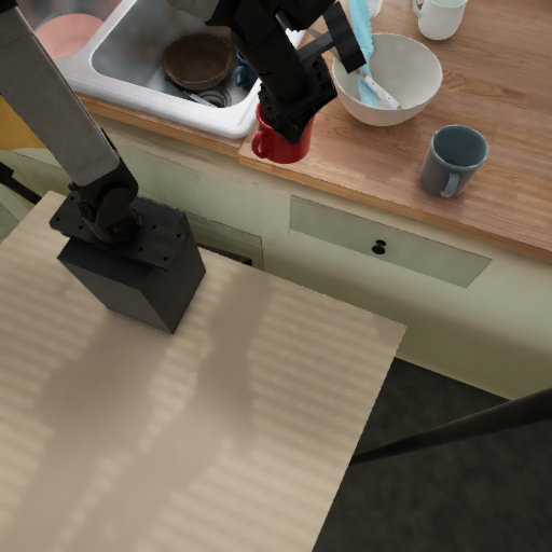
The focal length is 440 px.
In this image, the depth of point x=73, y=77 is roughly 89.1 cm.
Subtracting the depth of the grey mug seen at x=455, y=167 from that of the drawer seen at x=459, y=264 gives 18.5 cm.
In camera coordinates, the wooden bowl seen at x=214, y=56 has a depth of 117.7 cm.
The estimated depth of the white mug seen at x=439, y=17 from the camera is 88.1 cm.
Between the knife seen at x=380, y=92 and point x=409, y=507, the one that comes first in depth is the knife seen at x=380, y=92.
